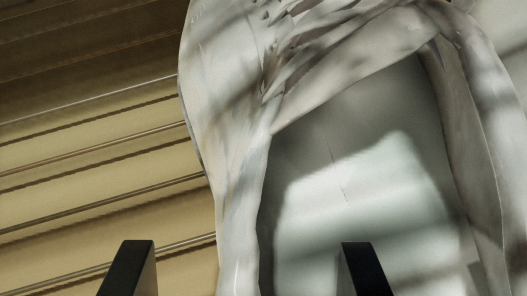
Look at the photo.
Compute the lateral displacement of the shoe rack at x=68, y=213 from the center of the fingertips. Write numbers in words.
=> left eight centimetres
If the gripper moves 3 centimetres in the direction it points, is it still short of point x=335, y=184, or not? Reply YES or NO.
=> YES
Left or right: which way must the jaws travel to line up with point x=142, y=32?
=> left
Where is point x=142, y=32 vertically relative to where my hand is pointing, in the wrist camera image? Write numbers in words.
=> up four centimetres
Is the robot's tool lined up with point x=301, y=145, allowing 5 centimetres of error? Reply YES or NO.
=> YES
Which side of the fingers is point x=335, y=184 on, and how far over? Write numbers in words.
=> right three centimetres
How far does the arm still need to advance before the fingertips are even with point x=142, y=32? Write numbers in words.
=> twenty-two centimetres
Give me the range from the camera to the shoe rack at x=68, y=213. Write numbers in words.
=> twenty-three centimetres
